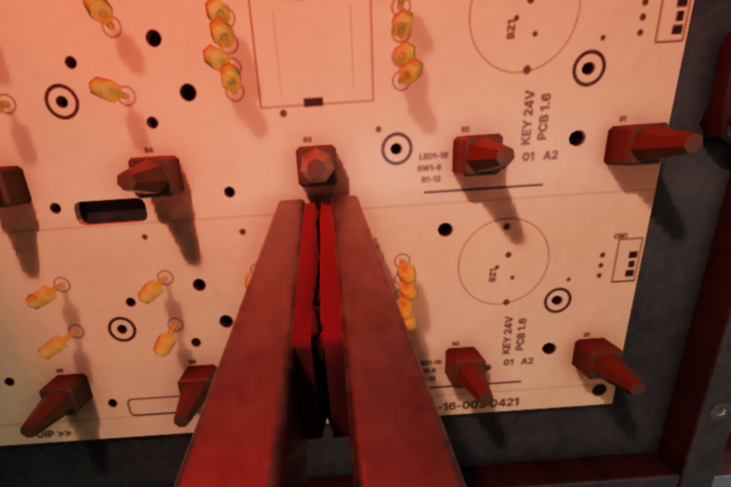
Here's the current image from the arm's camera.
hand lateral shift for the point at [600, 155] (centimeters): right by 6
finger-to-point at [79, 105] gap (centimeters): 6
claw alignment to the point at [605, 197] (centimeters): right by 7 and up by 1
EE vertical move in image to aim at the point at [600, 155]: up
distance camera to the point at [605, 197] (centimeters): 8
